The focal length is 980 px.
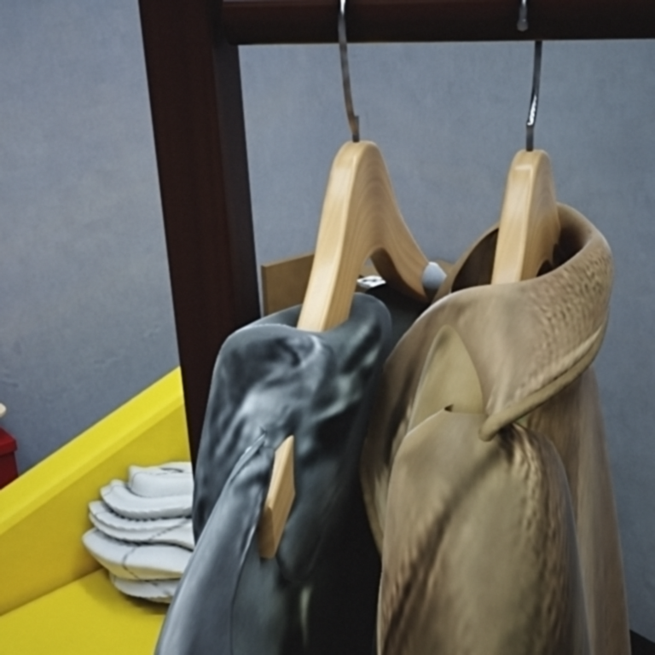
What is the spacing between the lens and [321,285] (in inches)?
16.55

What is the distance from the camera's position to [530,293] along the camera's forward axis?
37.5 centimetres

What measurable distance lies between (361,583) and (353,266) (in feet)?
0.58

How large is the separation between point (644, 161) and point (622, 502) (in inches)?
28.09

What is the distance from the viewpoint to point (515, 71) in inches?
77.97

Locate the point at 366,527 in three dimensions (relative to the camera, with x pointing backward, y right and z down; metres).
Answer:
(-0.516, 0.020, 0.105)

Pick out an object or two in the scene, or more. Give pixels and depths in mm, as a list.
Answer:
- tan coat [502,420]: 348 mm
- light wooden hanger [356,201]: 441 mm

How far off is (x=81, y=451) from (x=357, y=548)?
4.378 feet

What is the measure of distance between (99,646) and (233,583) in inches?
52.65

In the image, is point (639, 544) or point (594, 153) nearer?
point (594, 153)

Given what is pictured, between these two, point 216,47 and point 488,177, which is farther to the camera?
point 488,177

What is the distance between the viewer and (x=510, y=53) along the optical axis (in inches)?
77.92

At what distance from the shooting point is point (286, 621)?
0.41 meters

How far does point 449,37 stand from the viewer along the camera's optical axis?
1.371 ft

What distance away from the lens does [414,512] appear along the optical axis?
34.1 centimetres

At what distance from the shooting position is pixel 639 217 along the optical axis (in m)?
1.84

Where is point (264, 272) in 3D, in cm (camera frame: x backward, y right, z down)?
(-215.7, -13.8, -12.1)
